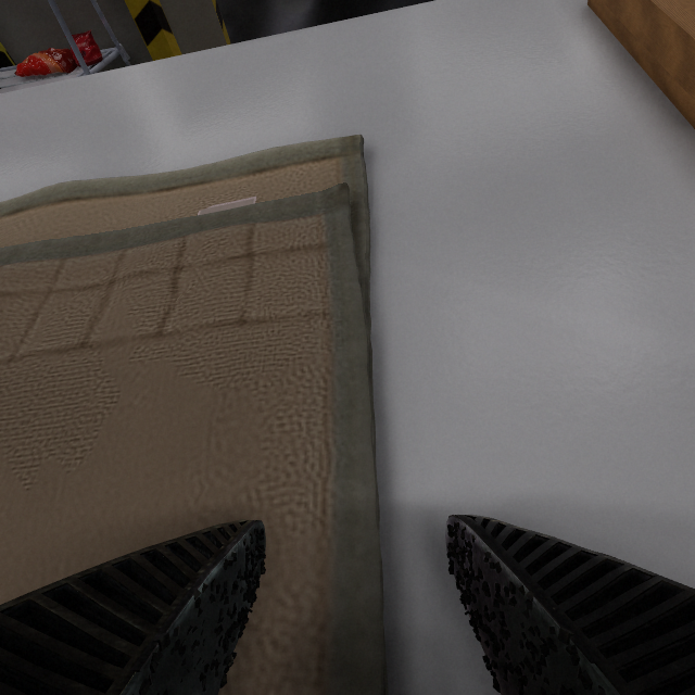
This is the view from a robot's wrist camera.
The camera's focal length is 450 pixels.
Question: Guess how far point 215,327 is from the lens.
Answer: 15.4 cm

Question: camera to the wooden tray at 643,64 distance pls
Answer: 22.3 cm

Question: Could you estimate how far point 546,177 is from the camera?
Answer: 18.6 cm

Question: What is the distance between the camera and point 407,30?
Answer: 30.8 cm

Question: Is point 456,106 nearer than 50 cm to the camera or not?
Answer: Yes

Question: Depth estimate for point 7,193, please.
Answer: 26.6 cm

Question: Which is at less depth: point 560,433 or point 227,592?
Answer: Point 227,592

